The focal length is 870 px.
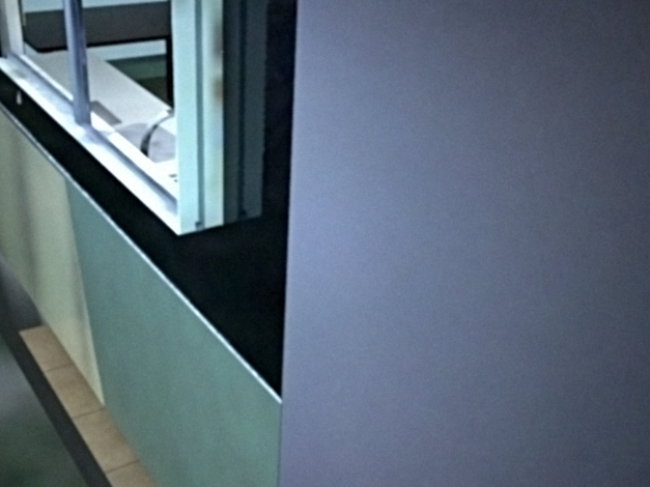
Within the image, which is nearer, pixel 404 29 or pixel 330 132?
pixel 404 29

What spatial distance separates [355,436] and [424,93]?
26.29 inches

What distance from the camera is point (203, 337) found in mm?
2420

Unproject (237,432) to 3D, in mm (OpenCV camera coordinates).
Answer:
(-236, 513, 2365)

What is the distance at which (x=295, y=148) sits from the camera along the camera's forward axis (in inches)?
59.37

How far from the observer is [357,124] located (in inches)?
52.67

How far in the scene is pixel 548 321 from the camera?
1.084 metres

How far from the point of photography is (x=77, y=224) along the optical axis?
322.1 centimetres

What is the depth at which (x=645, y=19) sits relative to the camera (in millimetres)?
875

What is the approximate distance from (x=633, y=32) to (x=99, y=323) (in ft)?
8.857

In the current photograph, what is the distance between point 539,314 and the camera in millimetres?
1095

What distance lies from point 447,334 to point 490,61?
0.406 metres

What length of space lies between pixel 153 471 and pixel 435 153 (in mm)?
2252

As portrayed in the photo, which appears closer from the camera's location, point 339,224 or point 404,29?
point 404,29

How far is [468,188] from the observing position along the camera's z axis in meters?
1.156

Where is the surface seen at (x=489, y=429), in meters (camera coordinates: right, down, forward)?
(0.233, 0.263, 1.230)

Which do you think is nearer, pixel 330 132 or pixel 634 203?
pixel 634 203
